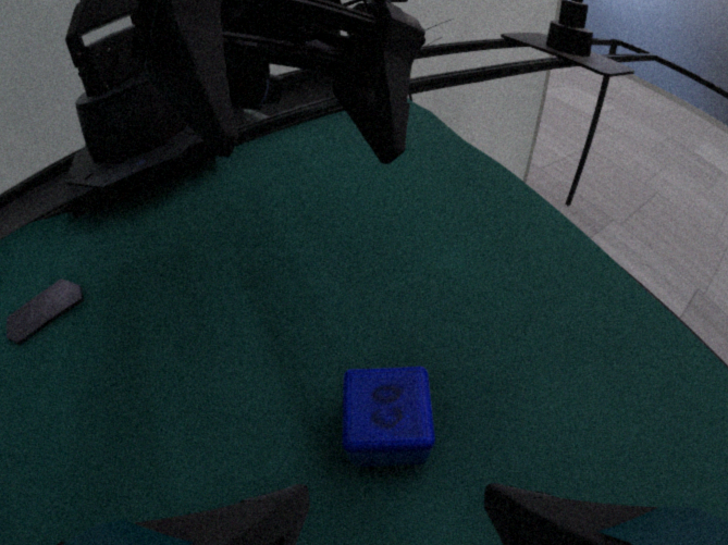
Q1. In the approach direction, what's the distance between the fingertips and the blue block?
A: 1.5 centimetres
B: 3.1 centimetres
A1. B

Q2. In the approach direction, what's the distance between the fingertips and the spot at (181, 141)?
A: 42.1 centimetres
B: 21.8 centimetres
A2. B

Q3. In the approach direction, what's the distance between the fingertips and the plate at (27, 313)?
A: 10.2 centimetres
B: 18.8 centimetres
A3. A

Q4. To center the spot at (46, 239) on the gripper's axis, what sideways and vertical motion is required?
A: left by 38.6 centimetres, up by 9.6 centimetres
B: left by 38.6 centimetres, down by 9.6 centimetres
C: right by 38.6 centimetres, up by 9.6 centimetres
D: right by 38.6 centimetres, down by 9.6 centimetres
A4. A

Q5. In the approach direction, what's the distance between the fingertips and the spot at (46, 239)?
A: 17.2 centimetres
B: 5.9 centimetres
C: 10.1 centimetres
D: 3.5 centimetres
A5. A

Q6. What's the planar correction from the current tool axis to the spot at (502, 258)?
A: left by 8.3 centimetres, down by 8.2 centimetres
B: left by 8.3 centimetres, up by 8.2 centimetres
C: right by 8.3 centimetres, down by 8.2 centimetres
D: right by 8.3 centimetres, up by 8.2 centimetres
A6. D

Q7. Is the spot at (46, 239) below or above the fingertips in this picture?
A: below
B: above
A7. B

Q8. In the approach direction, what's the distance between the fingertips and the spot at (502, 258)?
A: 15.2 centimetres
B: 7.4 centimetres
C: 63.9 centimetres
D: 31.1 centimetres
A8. A

